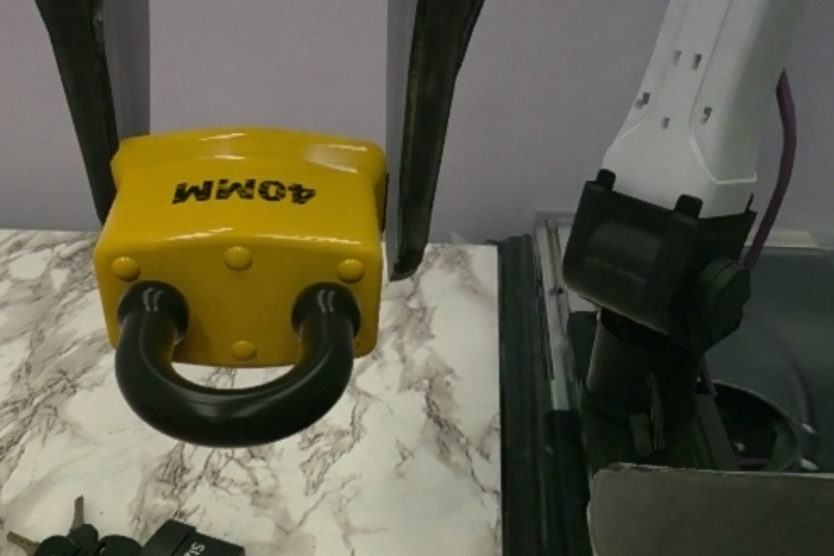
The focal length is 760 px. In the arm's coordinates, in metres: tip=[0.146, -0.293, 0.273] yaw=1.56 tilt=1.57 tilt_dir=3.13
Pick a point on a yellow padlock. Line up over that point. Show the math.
Yellow padlock: at (173, 254)
Where the gripper would land: below the image
Offset right in the image ≈ -0.012 m
Offset up in the image ≈ 0.014 m
Image right, in the arm's axes = (cos(yaw), sin(yaw)) = (cos(1.56), sin(1.56)) = (0.011, 1.000)
Image up, in the arm's axes = (-sin(yaw), cos(yaw)) = (-1.000, 0.011)
Move = offset right × image right + offset up × image up = -0.012 × (0.011, 1.000) + 0.014 × (-1.000, 0.011) = (-0.014, -0.012) m
Target = tip + move = (0.146, -0.293) + (-0.014, -0.012) = (0.132, -0.305) m
Distance to move = √((-0.014)² + (-0.012)²) = 0.018 m
Lined up before moving (within 0.02 m)? 0.018 < 0.02, so yes
